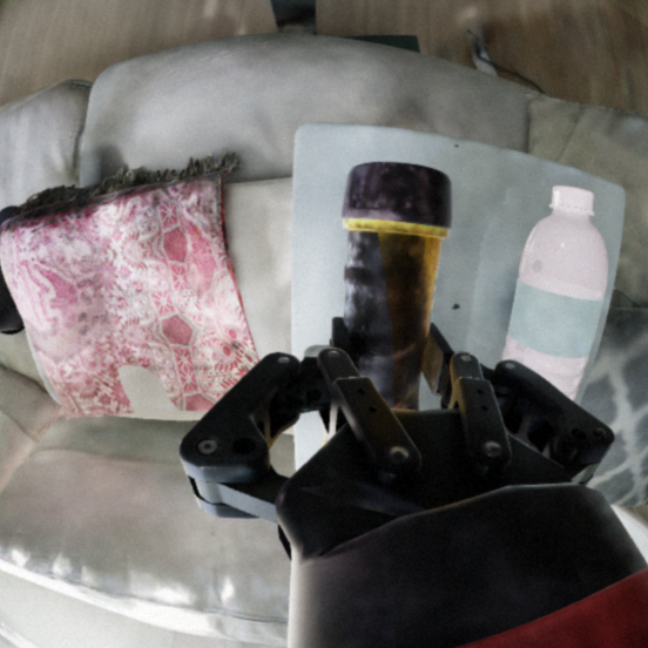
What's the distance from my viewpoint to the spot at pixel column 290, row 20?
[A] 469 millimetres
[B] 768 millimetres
[A]
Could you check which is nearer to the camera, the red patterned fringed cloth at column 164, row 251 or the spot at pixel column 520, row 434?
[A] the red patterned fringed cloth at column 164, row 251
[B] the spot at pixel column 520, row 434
[B]
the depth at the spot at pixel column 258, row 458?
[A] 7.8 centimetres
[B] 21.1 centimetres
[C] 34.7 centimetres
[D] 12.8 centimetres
[A]
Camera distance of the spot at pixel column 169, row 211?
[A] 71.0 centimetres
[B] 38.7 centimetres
[B]
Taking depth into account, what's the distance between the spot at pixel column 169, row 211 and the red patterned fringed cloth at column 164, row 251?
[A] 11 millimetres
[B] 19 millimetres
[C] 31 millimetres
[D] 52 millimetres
[D]
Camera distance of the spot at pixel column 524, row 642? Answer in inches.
0.8 inches
